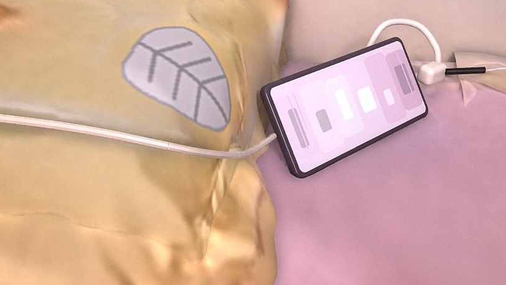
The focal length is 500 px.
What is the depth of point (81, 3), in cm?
37.7
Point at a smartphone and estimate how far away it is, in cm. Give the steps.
Pixel: (364, 95)
Opposite edges: (351, 52), (394, 132)
Size in pixels = √((394 - 351)² + (132 - 52)²) = 91 px
True size ≈ 7.9 cm
Depth = focal length × true size / size in pixels = 500 × 7.9 / 91 = 43.4 cm
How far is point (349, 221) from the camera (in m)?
0.345
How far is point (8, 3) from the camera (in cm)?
36.4
